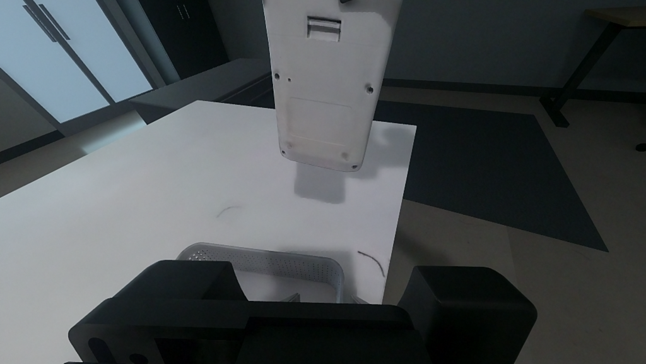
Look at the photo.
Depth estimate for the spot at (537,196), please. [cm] Around 121.8 centimetres.
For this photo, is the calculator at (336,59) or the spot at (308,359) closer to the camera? The spot at (308,359) is nearer the lens.
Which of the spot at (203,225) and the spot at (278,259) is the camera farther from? The spot at (203,225) is deeper.
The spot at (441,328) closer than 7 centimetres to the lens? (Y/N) Y.
